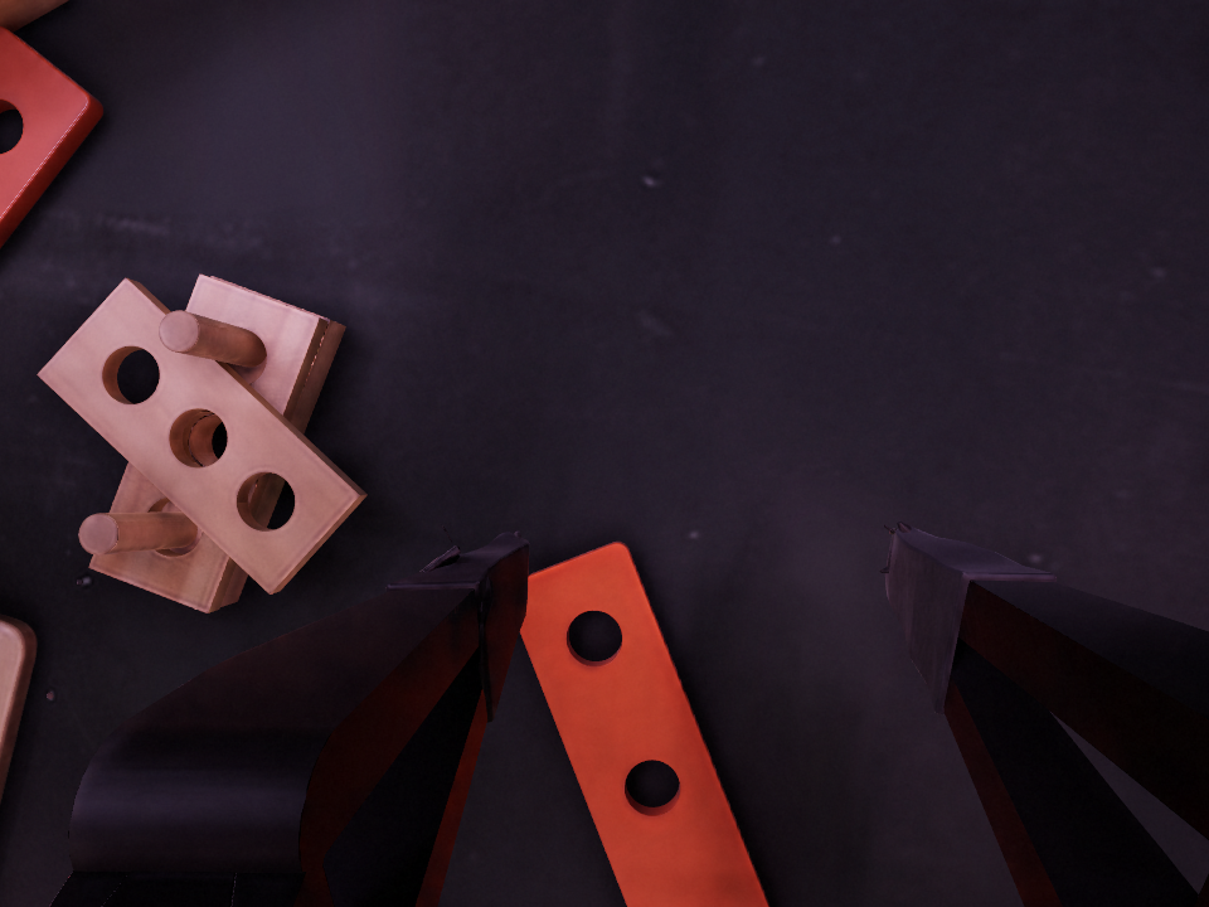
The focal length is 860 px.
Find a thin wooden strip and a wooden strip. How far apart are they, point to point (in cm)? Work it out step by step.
Thin wooden strip: at (88, 349), depth: about 18.3 cm
Wooden strip: at (244, 309), depth: about 18.7 cm
Difference across the image: about 3.3 cm
Depth difference = 18.7 - 18.3 = 0.4 cm
Distance = sqrt(difference across the image^2 + depth difference^2) = sqrt(3.3^2 + 0.4^2) = 3.3 cm
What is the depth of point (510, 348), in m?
0.201
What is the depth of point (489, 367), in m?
0.201
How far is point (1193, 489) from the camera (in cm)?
19.5
